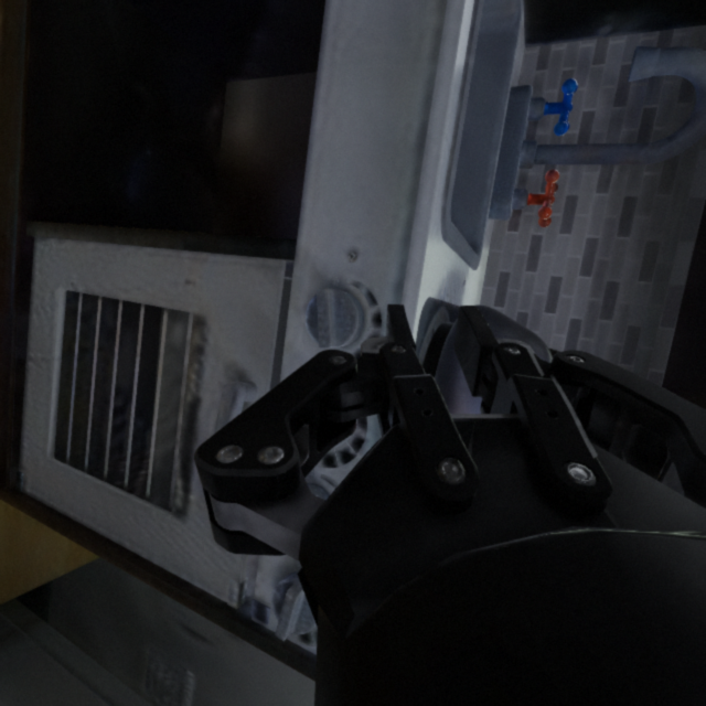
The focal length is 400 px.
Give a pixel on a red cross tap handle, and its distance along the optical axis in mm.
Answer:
(537,199), 407 mm

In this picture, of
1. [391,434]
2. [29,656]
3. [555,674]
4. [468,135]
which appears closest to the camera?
[555,674]

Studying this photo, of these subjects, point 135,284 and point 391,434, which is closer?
point 391,434

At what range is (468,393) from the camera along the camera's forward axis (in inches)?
9.78

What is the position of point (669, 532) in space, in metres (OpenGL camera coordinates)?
(0.036, -0.021, -0.046)

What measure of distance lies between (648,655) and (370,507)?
0.048 metres

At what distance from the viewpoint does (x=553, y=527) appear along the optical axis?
73mm

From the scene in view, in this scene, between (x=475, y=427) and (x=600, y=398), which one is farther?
(x=600, y=398)

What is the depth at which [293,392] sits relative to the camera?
10.7 cm

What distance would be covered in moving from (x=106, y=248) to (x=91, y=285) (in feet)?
0.135

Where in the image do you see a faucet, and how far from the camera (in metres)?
(669, 148), 0.356 metres

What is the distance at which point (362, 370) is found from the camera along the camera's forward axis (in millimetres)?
127

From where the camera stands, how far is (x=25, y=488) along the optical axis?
453 mm

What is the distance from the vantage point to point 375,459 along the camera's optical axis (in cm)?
8.8

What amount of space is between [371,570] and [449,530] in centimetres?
1.6

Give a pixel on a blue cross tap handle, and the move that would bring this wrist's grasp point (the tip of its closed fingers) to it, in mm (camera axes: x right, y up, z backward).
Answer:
(562, 129), offset (169, 204, -214)

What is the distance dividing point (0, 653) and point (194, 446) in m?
0.565

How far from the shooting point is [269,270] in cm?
30.9

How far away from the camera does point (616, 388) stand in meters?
0.110

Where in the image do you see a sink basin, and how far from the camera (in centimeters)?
(474, 179), 40.3 centimeters

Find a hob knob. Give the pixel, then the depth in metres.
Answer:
[340,311], 0.266 metres

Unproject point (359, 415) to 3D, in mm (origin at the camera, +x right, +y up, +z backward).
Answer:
(2, -20, -129)
